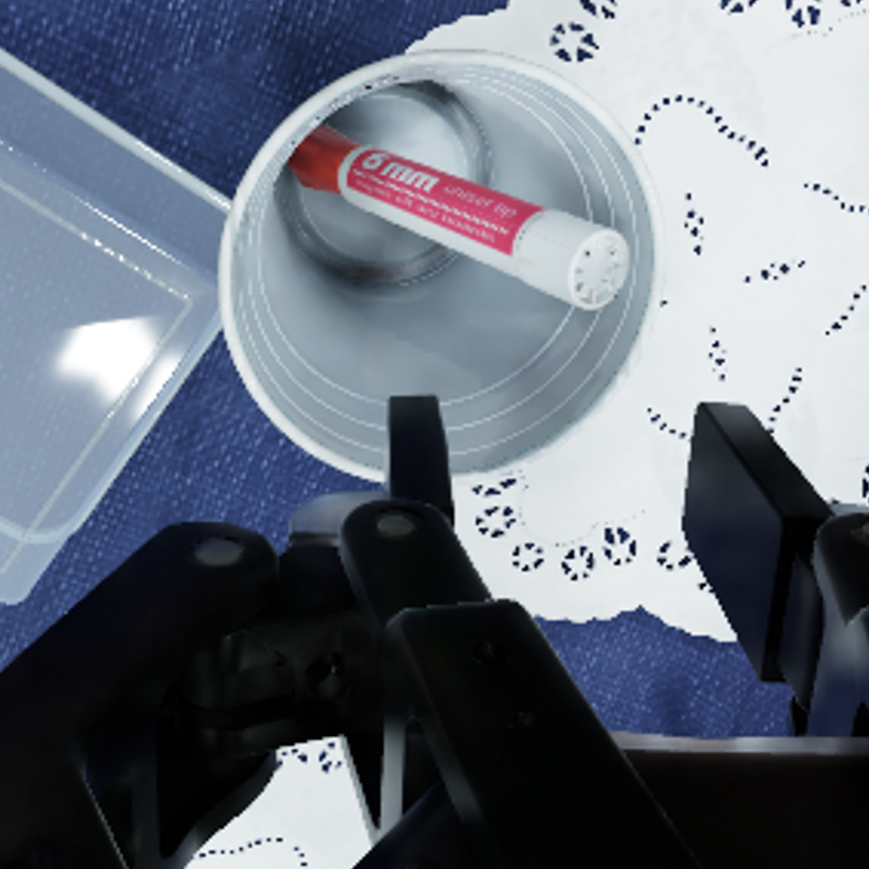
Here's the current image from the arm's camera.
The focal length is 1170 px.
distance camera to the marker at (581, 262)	25.5 centimetres
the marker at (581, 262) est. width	1.7 centimetres
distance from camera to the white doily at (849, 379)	39.0 centimetres
